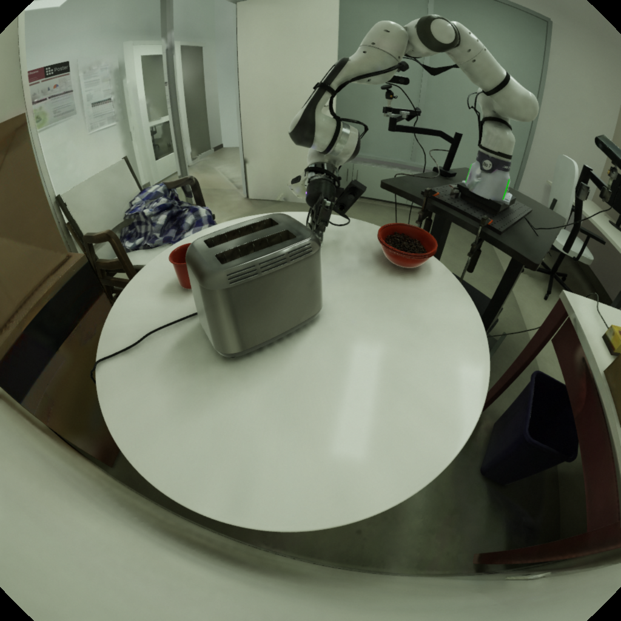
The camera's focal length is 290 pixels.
Which one is farther, camera-wise: the red bowl at 412,230 or the silver toaster at 252,283?
The red bowl.
Relative to the camera, is point 114,506 farther off than the dark bin at 536,415? Reply YES or NO.
NO.
depth from camera for point 339,377
49 centimeters.
As seen in the photo, which lies farther from the camera: point 530,471 or point 483,62?
Point 530,471.
